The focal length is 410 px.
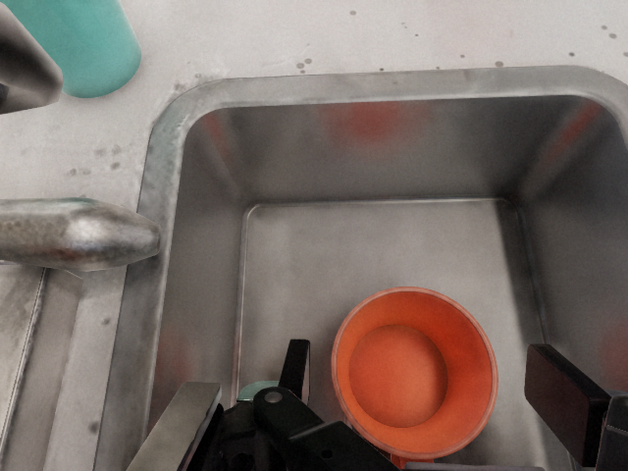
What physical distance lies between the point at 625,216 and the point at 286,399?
13.2 cm

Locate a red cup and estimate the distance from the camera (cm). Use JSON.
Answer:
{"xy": [428, 411], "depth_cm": 17.4}

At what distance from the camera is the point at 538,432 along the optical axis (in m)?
0.171

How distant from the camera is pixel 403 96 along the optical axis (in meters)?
0.156

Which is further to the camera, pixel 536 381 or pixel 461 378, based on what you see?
pixel 461 378

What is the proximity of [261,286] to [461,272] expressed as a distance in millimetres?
97

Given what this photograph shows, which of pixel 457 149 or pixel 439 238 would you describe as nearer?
pixel 457 149

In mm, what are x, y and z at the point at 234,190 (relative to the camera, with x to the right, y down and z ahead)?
(-38, -21, 198)

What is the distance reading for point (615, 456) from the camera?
80 millimetres

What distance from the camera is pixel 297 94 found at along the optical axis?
6.23 inches

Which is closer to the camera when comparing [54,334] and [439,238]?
[54,334]

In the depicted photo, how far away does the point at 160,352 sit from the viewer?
126mm

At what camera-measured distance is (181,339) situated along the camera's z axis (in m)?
0.140

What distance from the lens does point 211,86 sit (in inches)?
6.41

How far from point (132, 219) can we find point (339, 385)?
8.7 cm

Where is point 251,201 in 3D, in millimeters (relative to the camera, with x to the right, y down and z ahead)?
(-32, -18, 214)

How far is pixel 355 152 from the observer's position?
18.3cm

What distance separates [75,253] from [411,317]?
12.9cm
